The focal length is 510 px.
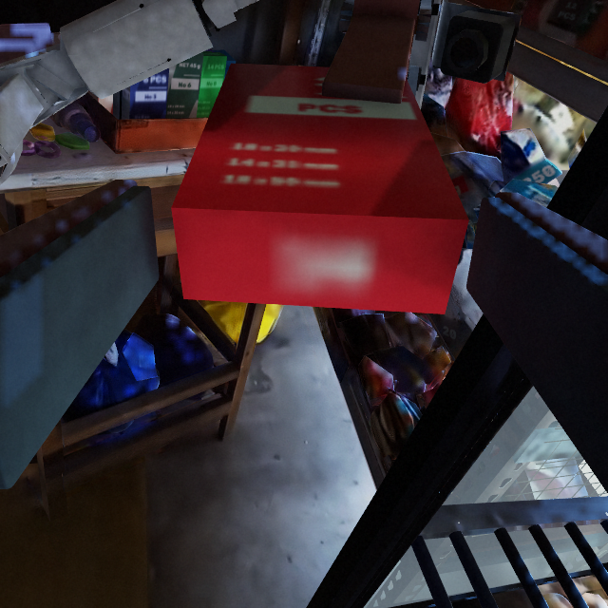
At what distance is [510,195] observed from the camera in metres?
0.097

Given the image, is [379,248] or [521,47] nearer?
[379,248]

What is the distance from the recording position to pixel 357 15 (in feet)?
0.579

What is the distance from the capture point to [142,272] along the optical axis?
0.096 meters

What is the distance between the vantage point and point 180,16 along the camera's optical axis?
1.175 feet

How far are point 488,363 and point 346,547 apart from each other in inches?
11.30

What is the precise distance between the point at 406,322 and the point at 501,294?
3.251ft

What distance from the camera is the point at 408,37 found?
0.530ft

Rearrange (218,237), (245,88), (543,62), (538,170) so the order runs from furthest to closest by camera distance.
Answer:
1. (538,170)
2. (543,62)
3. (245,88)
4. (218,237)

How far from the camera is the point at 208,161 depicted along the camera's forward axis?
104 millimetres

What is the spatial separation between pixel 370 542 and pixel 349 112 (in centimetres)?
43.5

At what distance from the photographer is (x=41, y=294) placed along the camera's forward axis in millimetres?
59

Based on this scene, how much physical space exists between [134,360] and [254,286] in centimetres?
94.6

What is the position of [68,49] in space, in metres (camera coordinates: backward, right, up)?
(-0.359, -0.164, 0.178)

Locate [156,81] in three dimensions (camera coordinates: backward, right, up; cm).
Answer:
(-67.0, -19.3, 29.0)

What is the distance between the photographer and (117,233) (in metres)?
0.082

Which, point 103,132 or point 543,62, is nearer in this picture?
point 543,62
